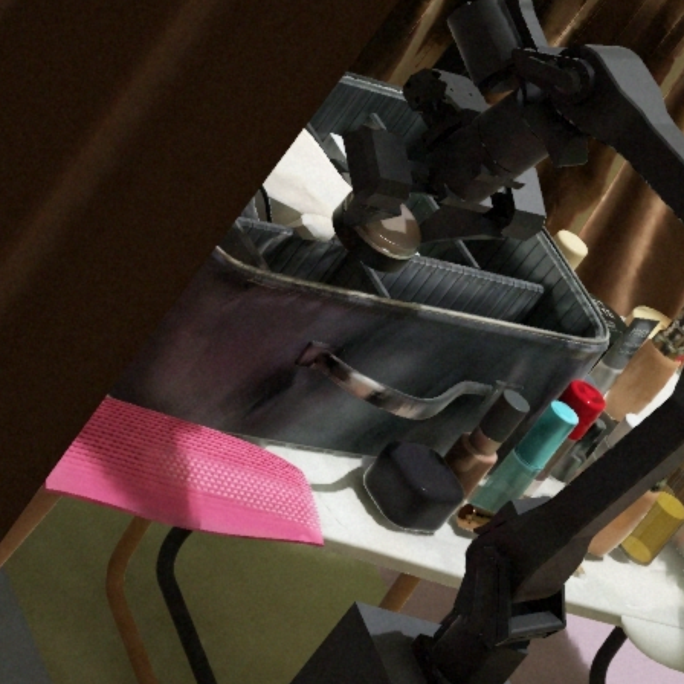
(1) Guess how far the pink mesh cloth at (165, 466) is from the lens.
Solution: Its depth is about 3.00 m.
(2) How far is the black cushion case at (402, 474) from me, looking through this camera?
Solution: Somewhere near 3.16 m.
(3) how far away is the spot at (367, 107) from the camera in this shot
Solution: Estimated at 3.43 m.
(4) checking depth order, the spot at (666, 193) or the spot at (611, 324) nearer the camera?
Solution: That's the spot at (666, 193).
(5) Which one is less deep in the scene, the spot at (159, 307) or the spot at (654, 622)?
Solution: Should be the spot at (159, 307).
(6) Depth reading at the spot at (554, 403)?
Solution: The spot at (554, 403) sits about 3.23 m away.
(7) Find the distance between the black cushion case at (402, 474) and the spot at (367, 107).
Solution: Around 0.42 m, point to point.
(8) Work out how far the spot at (455, 435) is from the camera's viewpoint.
Solution: Its depth is about 3.26 m.
